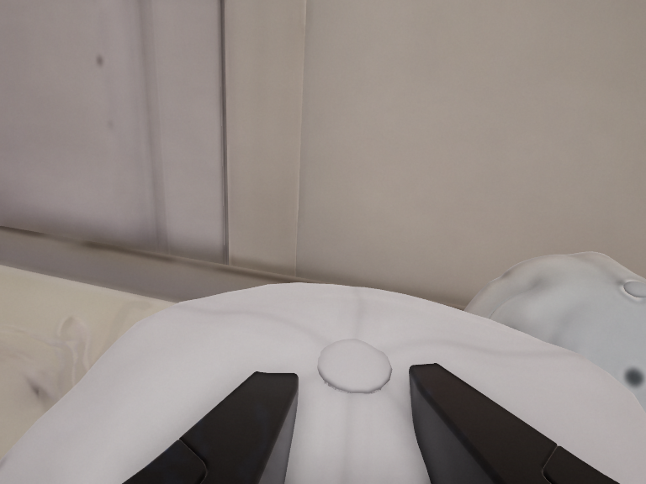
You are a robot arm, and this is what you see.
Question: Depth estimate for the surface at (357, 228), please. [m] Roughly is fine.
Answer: 0.58 m

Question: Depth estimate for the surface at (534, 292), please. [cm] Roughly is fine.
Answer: 37 cm

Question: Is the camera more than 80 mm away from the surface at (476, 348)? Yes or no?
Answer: yes

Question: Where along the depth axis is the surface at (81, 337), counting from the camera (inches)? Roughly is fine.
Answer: 20 in

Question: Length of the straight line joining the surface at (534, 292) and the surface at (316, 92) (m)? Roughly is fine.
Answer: 0.25 m

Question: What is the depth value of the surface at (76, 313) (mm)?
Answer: 524 mm

